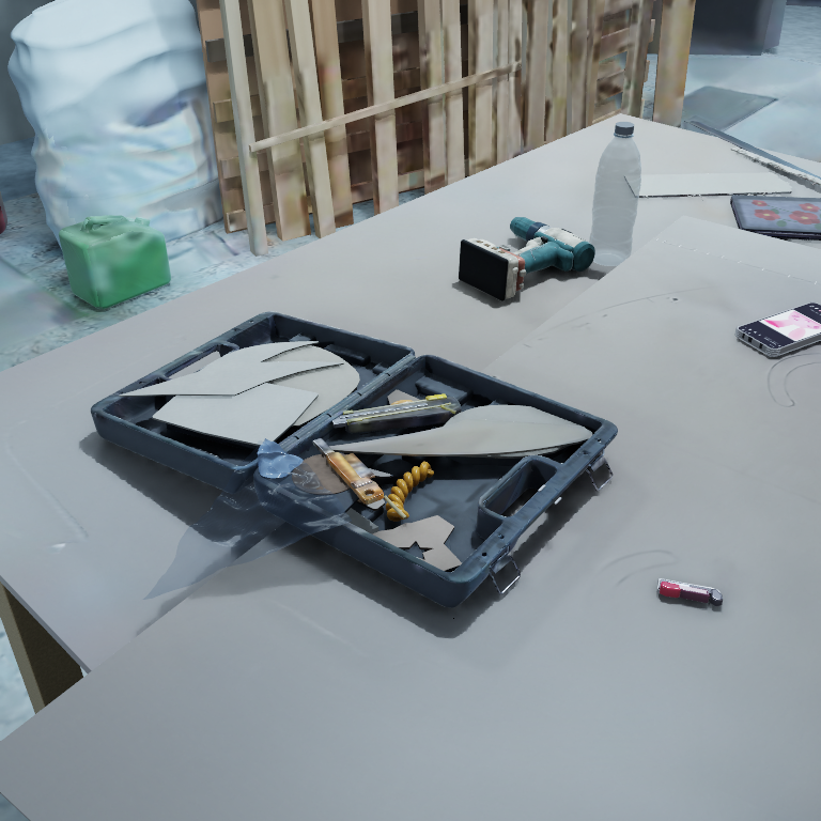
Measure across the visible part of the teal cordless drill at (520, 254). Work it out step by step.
Physical size: about 21.0 cm
Opposite edges: (458, 278), (574, 235)
Size in pixels = sqrt((574 - 458)^2 + (278 - 235)^2) = 124 px
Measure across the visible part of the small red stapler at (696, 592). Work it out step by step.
Physical size: about 6.2 cm
Opposite edges: (657, 585), (722, 598)
Size in pixels = sqrt((722 - 657)^2 + (598 - 585)^2) = 66 px
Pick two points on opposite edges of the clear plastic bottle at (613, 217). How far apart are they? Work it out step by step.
Physical size: about 21.4 cm
Opposite edges: (608, 266), (623, 135)
Size in pixels = sqrt((623 - 608)^2 + (266 - 135)^2) = 132 px
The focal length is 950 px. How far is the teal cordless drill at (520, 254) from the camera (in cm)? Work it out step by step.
Depth = focal length * physical size / size in pixels = 950 * 21.0 / 124 = 160.9 cm
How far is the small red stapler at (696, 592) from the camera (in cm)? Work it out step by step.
Depth = focal length * physical size / size in pixels = 950 * 6.2 / 66 = 89.2 cm
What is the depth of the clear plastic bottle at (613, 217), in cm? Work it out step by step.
Depth = focal length * physical size / size in pixels = 950 * 21.4 / 132 = 154.0 cm
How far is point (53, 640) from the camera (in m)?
1.43
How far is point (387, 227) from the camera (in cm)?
174.8
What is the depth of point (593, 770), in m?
0.77
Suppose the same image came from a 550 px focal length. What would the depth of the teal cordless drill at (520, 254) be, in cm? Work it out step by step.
Depth = focal length * physical size / size in pixels = 550 * 21.0 / 124 = 93.1 cm
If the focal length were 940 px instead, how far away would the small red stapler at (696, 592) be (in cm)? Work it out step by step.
Depth = focal length * physical size / size in pixels = 940 * 6.2 / 66 = 88.3 cm
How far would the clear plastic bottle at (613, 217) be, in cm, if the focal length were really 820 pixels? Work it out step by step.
Depth = focal length * physical size / size in pixels = 820 * 21.4 / 132 = 132.9 cm
